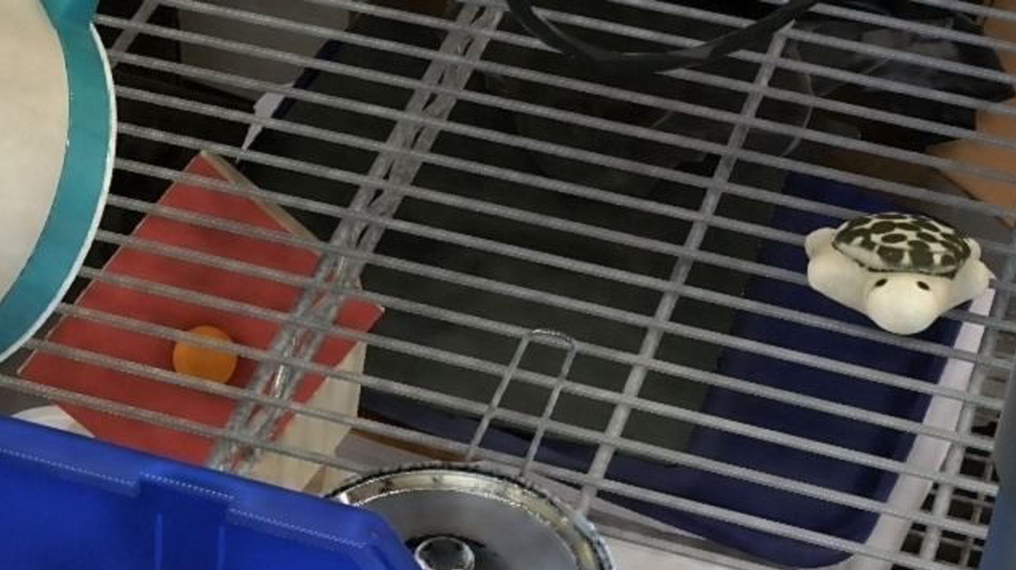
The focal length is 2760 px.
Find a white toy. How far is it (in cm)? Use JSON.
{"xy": [883, 258], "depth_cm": 89.0}
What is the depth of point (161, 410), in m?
1.195
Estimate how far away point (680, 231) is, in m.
1.519
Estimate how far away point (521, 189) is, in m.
1.527
